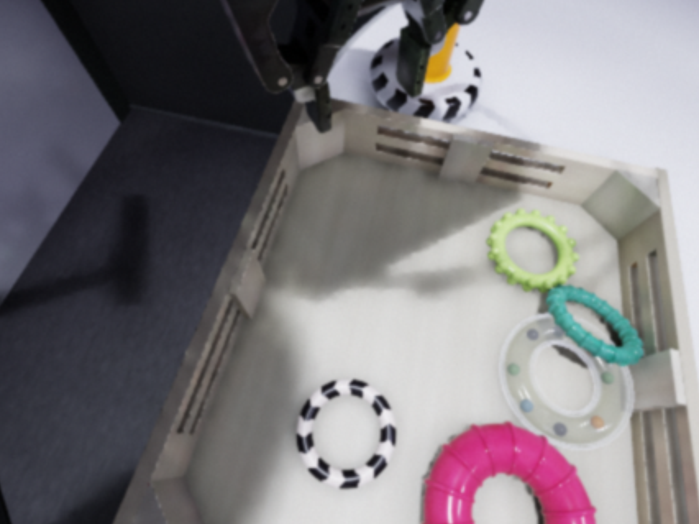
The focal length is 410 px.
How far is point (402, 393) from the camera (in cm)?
26.5
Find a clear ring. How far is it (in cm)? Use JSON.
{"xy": [517, 360], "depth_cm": 25.8}
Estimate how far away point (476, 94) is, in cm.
37.3
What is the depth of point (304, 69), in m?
0.20
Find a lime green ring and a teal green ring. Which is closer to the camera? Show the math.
Lime green ring: pixel (553, 280), depth ≈ 29.7 cm
Teal green ring: pixel (625, 358), depth ≈ 25.0 cm
Comparison: 25.0 < 29.7
Closer: teal green ring
